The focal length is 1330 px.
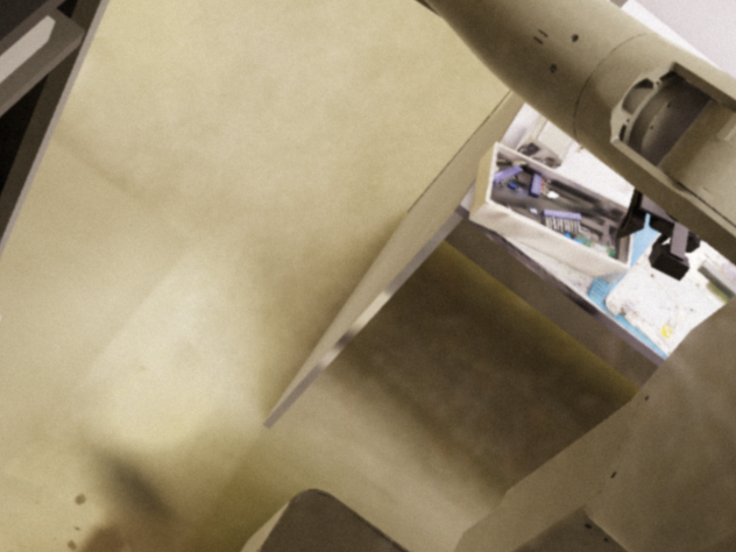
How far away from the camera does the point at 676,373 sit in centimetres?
129.3

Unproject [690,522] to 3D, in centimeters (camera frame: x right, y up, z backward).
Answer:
(25.1, -19.2, -102.0)

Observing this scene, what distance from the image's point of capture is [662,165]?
102.3 cm

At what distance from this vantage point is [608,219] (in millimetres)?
1775

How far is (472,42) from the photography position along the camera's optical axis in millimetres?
1182

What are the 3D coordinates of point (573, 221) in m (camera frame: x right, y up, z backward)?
(0.272, 0.072, -1.739)

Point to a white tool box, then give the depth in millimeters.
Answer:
(600, 218), 1770 millimeters

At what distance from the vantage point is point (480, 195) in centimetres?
169.3

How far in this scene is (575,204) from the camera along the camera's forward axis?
5.785 ft

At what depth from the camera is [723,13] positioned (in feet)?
6.620

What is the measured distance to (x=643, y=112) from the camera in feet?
3.444
